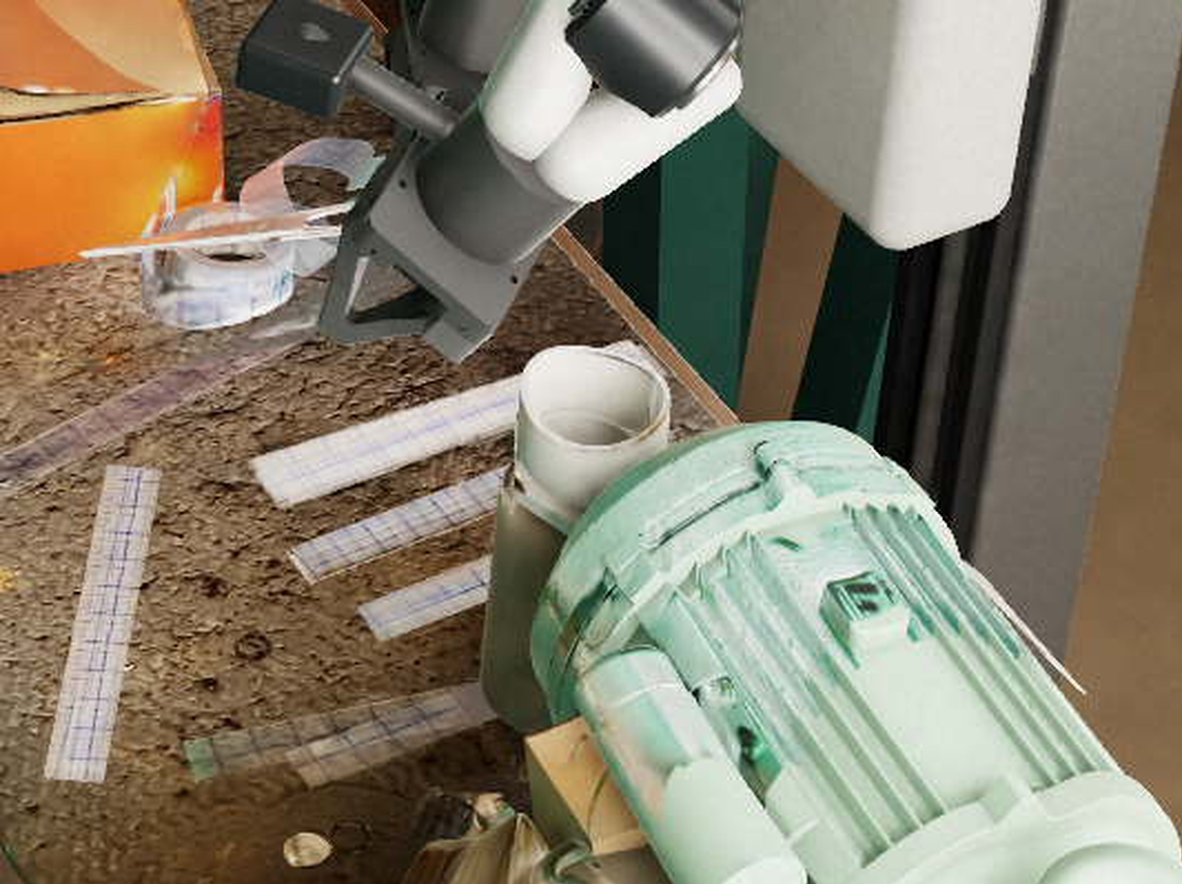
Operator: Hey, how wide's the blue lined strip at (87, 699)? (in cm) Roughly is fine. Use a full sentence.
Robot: For the blue lined strip at (87, 699), the width is 3 cm.
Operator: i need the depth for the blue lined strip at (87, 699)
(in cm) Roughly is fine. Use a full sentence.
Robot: In this image, the depth of the blue lined strip at (87, 699) is roughly 184 cm.
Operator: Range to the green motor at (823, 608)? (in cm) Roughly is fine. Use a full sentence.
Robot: In this image, the depth of the green motor at (823, 608) is roughly 164 cm.
